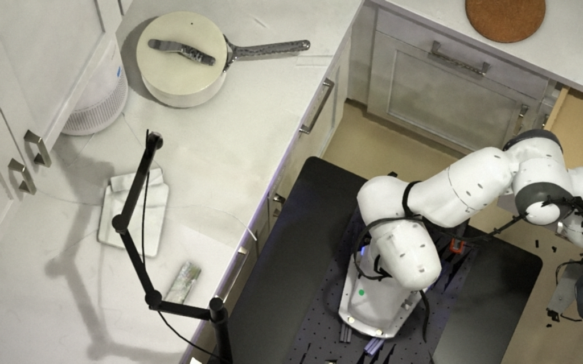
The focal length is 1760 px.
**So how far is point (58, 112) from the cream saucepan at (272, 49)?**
0.7m

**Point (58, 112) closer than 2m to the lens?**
no

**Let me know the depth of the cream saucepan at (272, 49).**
3.9m

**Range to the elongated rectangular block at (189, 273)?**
3.9m

